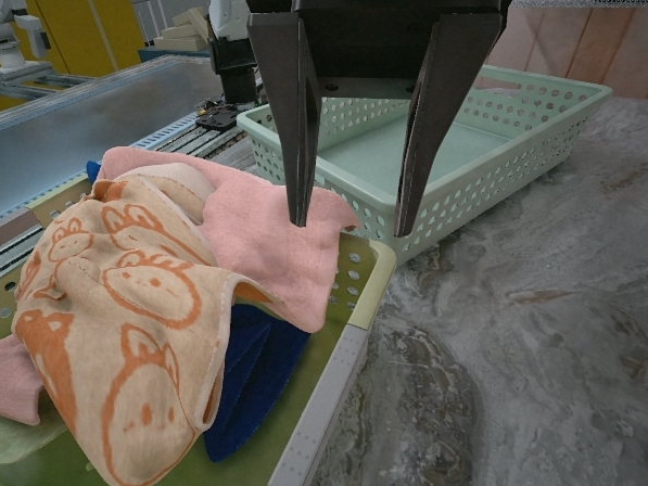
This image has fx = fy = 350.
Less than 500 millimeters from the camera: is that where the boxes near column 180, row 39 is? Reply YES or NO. NO
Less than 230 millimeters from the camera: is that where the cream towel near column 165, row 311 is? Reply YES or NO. YES
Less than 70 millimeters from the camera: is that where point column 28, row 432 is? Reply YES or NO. NO
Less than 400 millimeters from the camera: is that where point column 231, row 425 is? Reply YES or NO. YES
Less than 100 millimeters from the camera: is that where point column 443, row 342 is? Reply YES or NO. NO
